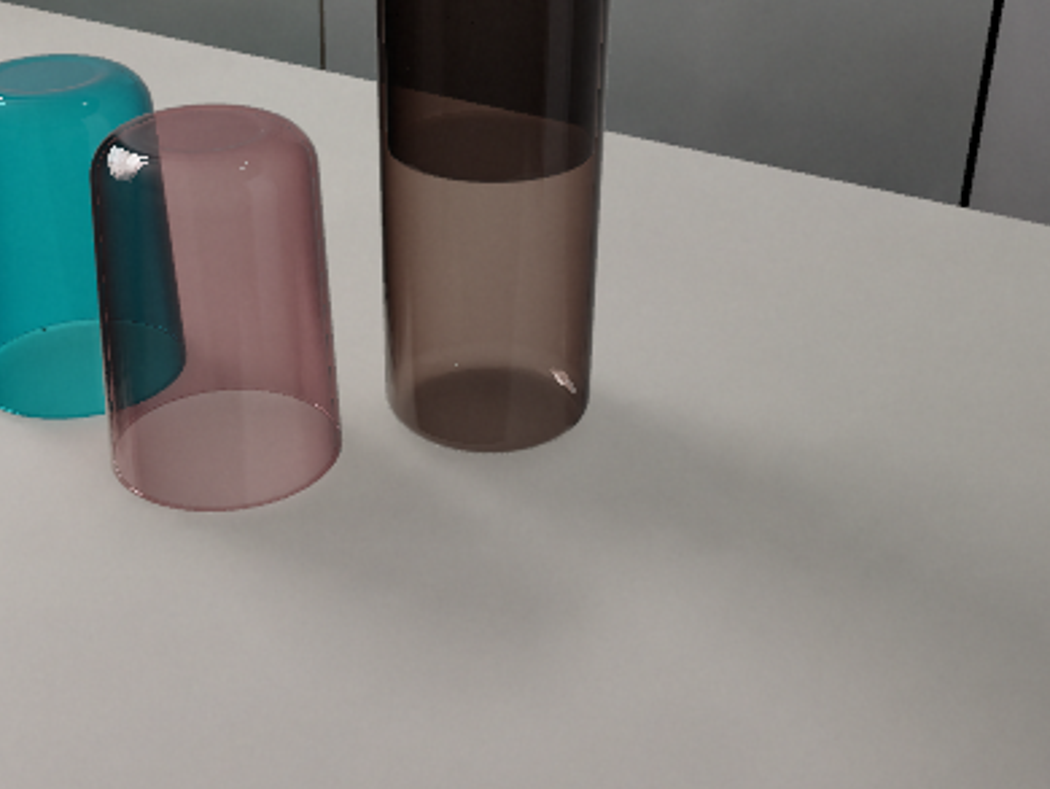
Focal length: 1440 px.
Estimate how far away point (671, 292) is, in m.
0.531
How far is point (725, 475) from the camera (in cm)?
42.2
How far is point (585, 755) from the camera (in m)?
0.321
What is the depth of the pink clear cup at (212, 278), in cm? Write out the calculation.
Real size: about 11.4 cm
Endpoints: (201, 105), (229, 511)
Apparent size = sqrt((229 - 201)^2 + (511 - 105)^2) = 407 px
Distance from the camera = focal length * real size / apparent size = 1440 * 11.4 / 407 = 40.3 cm
